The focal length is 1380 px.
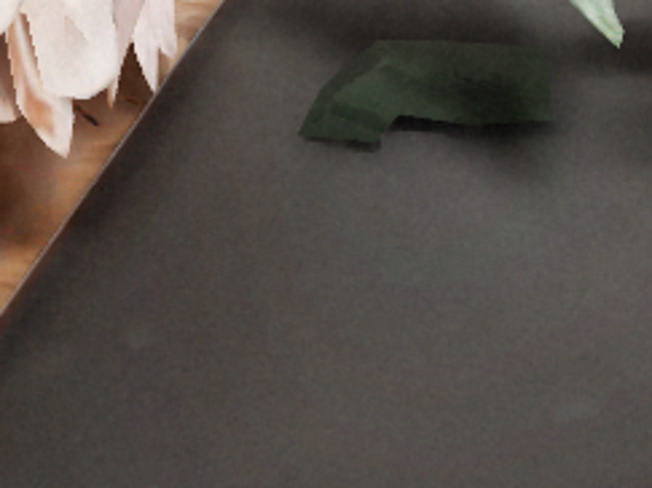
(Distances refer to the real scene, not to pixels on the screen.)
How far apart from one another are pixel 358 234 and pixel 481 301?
23 millimetres

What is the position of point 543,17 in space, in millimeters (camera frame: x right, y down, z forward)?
(43, -45, 271)

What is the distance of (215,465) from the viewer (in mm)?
175

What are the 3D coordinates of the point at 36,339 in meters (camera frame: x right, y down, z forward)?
(-0.040, 0.013, 0.191)

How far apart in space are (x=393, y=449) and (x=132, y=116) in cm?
9.1

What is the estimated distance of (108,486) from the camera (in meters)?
0.171

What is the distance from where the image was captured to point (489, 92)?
0.243 metres

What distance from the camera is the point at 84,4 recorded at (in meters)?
0.188

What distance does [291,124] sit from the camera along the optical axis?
0.772ft

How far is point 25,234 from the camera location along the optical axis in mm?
215

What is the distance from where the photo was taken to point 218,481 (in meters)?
0.173

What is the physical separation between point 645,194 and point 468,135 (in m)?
0.032

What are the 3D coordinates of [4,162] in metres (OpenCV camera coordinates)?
(-0.053, -0.014, 0.230)

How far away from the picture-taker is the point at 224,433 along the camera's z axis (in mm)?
179

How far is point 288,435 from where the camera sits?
7.08 inches

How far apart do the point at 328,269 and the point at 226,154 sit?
33mm
